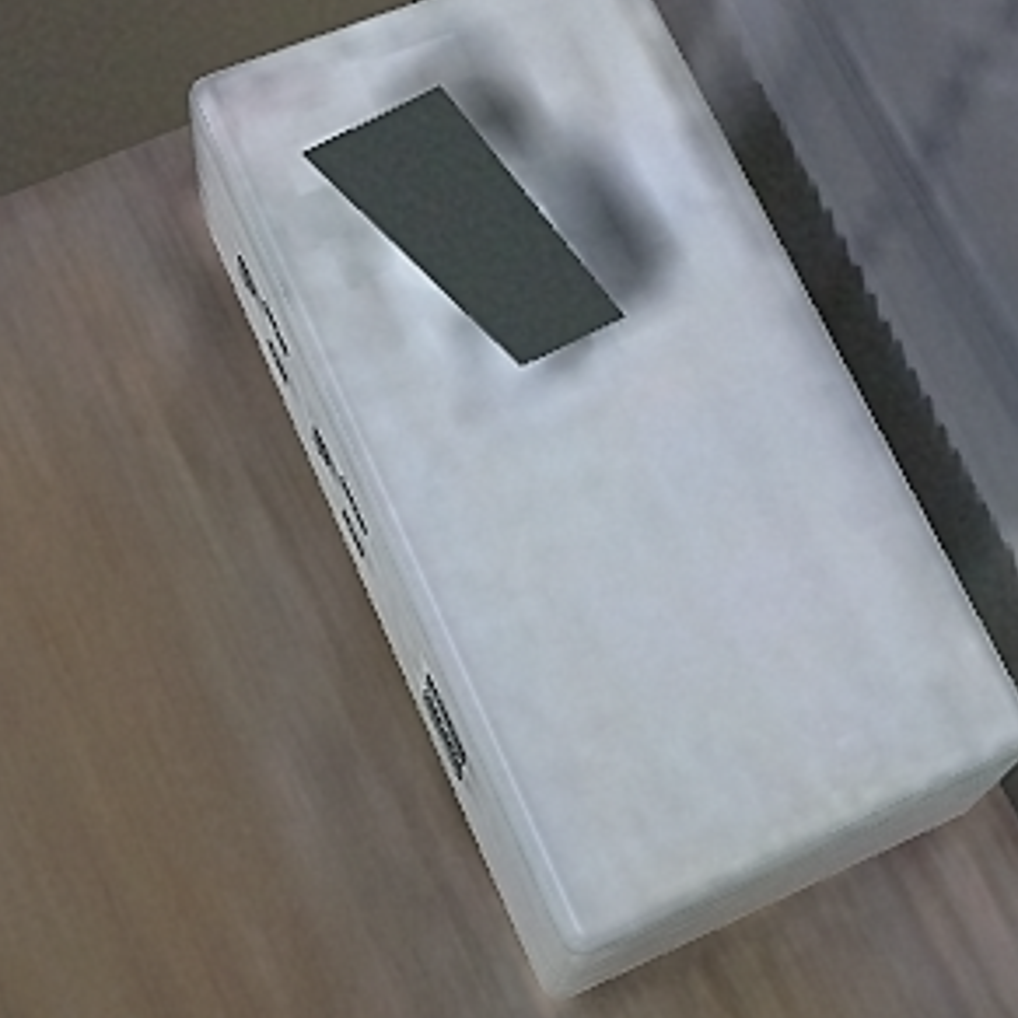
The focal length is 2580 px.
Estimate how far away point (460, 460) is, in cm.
35.8
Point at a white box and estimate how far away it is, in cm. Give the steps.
Pixel: (456, 257)
Opposite edges: (414, 3), (801, 888)
Size in the image = √((801 - 414)² + (888 - 3)²) = 966 px
Physical size ≈ 14.0 cm
Distance from the camera = focal length × physical size / size in the image = 2580 × 14.0 / 966 = 37.4 cm
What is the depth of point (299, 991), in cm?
37.3
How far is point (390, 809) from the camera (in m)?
0.39
